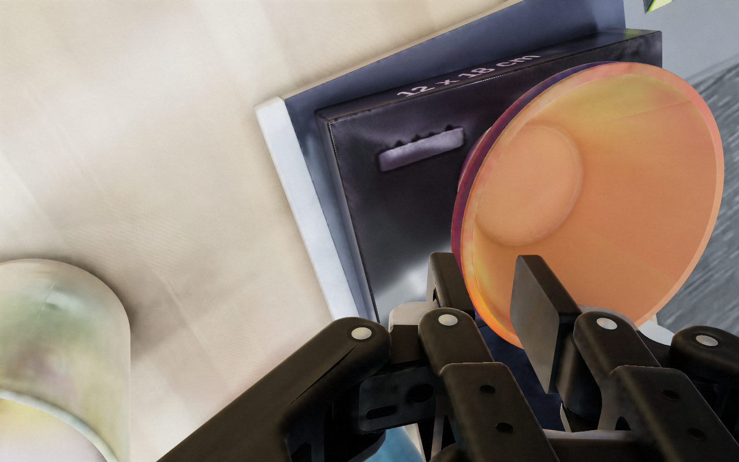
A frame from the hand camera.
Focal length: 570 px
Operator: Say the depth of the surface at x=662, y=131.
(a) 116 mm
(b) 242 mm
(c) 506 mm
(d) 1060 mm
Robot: b
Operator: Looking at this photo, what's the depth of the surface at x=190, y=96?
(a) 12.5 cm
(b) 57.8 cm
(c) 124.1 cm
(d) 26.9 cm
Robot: d
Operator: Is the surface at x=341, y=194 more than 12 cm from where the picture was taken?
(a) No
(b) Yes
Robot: b
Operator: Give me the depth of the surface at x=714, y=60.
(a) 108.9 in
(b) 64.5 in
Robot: b
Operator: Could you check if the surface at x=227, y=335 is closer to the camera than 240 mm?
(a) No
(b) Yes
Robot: a
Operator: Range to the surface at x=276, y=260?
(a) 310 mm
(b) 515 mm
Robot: a
